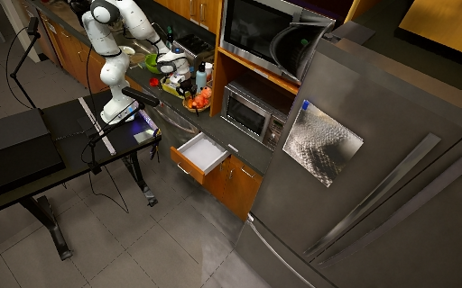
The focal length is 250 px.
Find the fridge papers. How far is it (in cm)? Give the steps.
Position in the image: (336, 148)
Edge pixels: (292, 126), (346, 164)
Size in the image = √((346 − 292)² + (164 − 126)²) = 66 px
Physical size ≈ 22.0 cm
Depth = focal length × physical size ÷ size in the image = 250 × 22.0 ÷ 66 = 83.3 cm
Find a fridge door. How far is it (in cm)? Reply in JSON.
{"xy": [374, 103], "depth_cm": 67.6}
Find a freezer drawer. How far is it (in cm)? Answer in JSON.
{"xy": [260, 240], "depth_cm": 159.7}
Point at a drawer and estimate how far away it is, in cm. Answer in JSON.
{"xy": [204, 157], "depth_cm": 168.9}
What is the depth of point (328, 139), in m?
0.813
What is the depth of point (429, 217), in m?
0.746
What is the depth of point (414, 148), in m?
0.667
